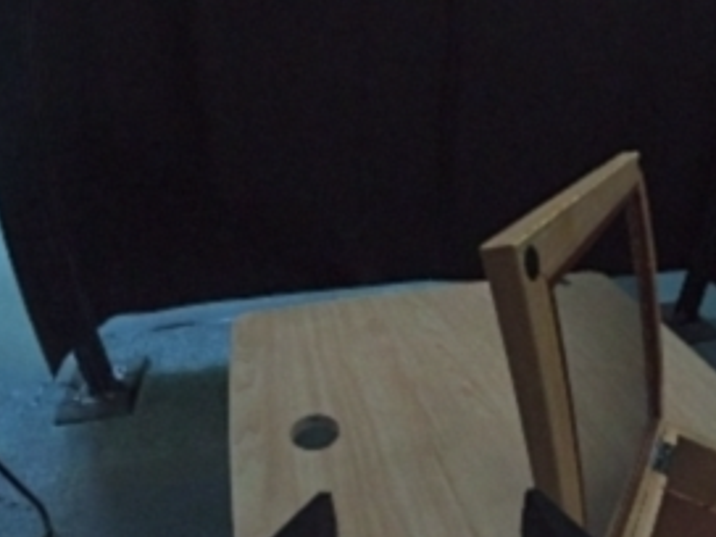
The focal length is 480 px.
Which one is closer to the lens, pixel (x=330, y=196) or pixel (x=519, y=301), in this image? Tell me briefly.
Answer:
Comparing pixel (x=330, y=196) and pixel (x=519, y=301), the smaller distance from the camera belongs to pixel (x=519, y=301).
How far does pixel (x=122, y=364) lie from the point of view of this shot, in inches? Tell me briefly.
Answer:
Pixel (x=122, y=364) sits 60.0 inches from the camera.
Is pixel (x=456, y=356) more distant from the camera than 39 inches? Reply YES or NO.
Answer:
NO
From the camera's point of view, which is nearer: pixel (x=672, y=519) or pixel (x=533, y=19)? Tell me briefly.
Answer:
In the depth comparison of pixel (x=672, y=519) and pixel (x=533, y=19), the closer one is pixel (x=672, y=519).
Camera-to-pixel (x=504, y=243) range, in inches? Tell me briefly.
Answer:
Pixel (x=504, y=243) sits 5.1 inches from the camera.
